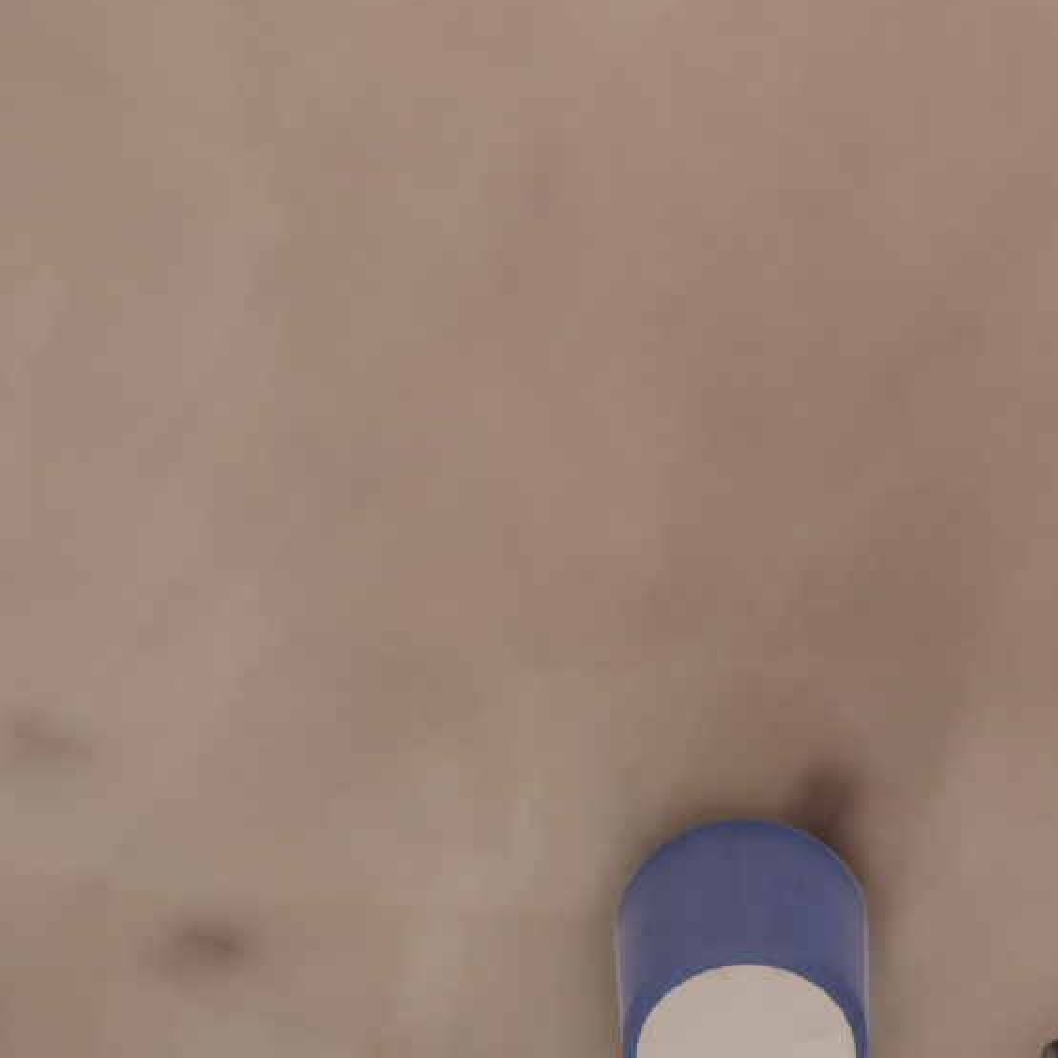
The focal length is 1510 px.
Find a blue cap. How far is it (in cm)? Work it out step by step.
Pixel: (723, 1037)
Edge pixels: (617, 985), (868, 985)
Size in pixels = 868 - 617 = 251 px
Real size ≈ 1.8 cm
Depth = focal length * real size / size in pixels = 1510 * 1.8 / 251 = 10.8 cm
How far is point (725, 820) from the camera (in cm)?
11.4
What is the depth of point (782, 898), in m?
0.106
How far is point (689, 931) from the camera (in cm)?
10.4
